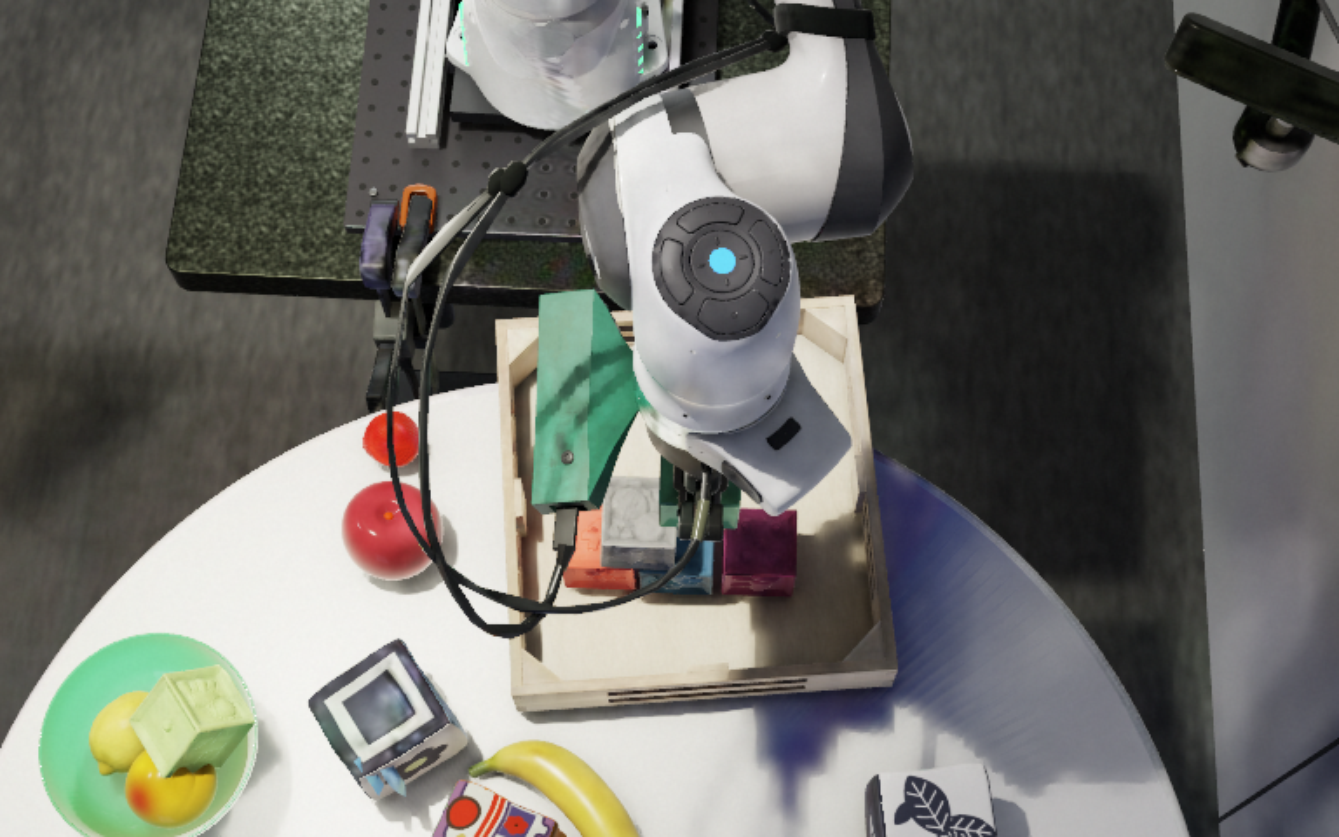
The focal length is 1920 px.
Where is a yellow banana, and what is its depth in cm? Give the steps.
Position in the image: (546, 776)
Endpoints: (497, 751), (634, 824)
Apparent size = √((634 - 497)² + (824 - 751)²) = 155 px
Actual size ≈ 11.2 cm
Depth = focal length · actual size / apparent size = 1920 · 11.2 / 155 = 138.7 cm
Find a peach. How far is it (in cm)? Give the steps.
Position in the image: (173, 797)
Endpoints: (125, 783), (211, 802)
Apparent size = √((211 - 125)² + (802 - 783)²) = 88 px
Actual size ≈ 6.1 cm
Depth = focal length · actual size / apparent size = 1920 · 6.1 / 88 = 133.1 cm
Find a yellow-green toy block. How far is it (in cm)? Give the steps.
Position in the image: (175, 724)
Endpoints: (144, 748), (238, 692)
Apparent size = √((238 - 144)² + (748 - 692)²) = 109 px
Actual size ≈ 7.5 cm
Depth = focal length · actual size / apparent size = 1920 · 7.5 / 109 = 132.1 cm
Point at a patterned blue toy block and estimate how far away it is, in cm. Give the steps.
Position in the image: (394, 696)
Endpoints: (339, 758), (436, 690)
Apparent size = √((436 - 339)² + (758 - 690)²) = 118 px
Actual size ≈ 8.1 cm
Depth = focal length · actual size / apparent size = 1920 · 8.1 / 118 = 131.8 cm
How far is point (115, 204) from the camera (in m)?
2.783
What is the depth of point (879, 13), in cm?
169.5
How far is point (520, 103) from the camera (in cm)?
158.2
